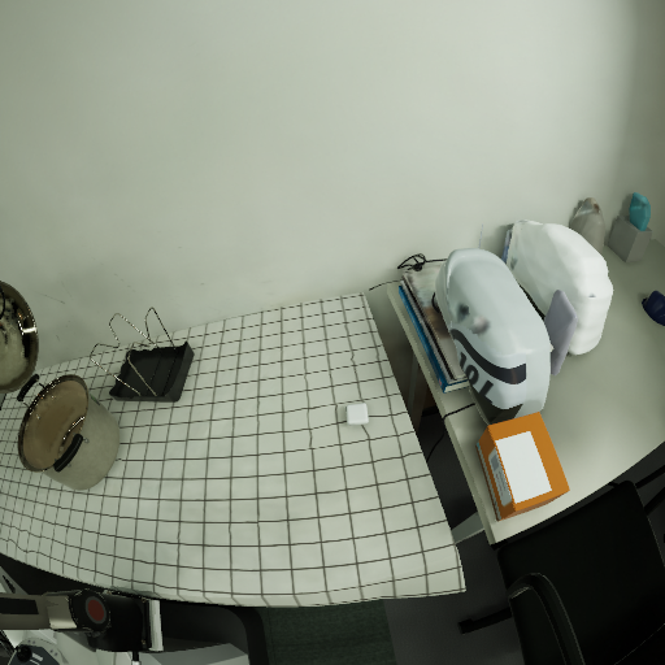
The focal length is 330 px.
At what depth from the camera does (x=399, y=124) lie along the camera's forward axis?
1.680ft

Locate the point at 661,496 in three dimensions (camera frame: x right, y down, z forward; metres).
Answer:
(0.856, 0.427, 0.456)

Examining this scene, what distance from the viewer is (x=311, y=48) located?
1.279ft

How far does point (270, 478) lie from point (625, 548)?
910 millimetres

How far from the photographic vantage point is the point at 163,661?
38.7cm

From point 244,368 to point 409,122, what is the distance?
1.919 feet

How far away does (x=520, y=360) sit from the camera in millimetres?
420

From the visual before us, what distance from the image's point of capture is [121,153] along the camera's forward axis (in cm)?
44.0

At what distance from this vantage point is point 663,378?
46.4 cm

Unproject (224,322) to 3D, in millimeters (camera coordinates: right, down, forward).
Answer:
(-261, -23, 757)

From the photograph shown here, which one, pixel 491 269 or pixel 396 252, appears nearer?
pixel 491 269

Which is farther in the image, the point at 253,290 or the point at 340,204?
the point at 253,290

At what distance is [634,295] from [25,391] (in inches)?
61.24

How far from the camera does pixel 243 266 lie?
675 millimetres

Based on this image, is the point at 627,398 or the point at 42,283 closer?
the point at 627,398

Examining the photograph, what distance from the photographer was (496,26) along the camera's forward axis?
1.195 ft

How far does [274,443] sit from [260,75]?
62.1cm

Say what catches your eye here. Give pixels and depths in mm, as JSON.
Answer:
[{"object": "cooking pot", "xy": [61, 444], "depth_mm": 549}, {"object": "grey box", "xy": [633, 247], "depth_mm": 687}, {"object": "bulging bag", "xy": [513, 338], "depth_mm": 426}, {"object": "orange cardboard box", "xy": [509, 457], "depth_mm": 382}, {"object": "black rack", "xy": [163, 373], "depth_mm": 668}]
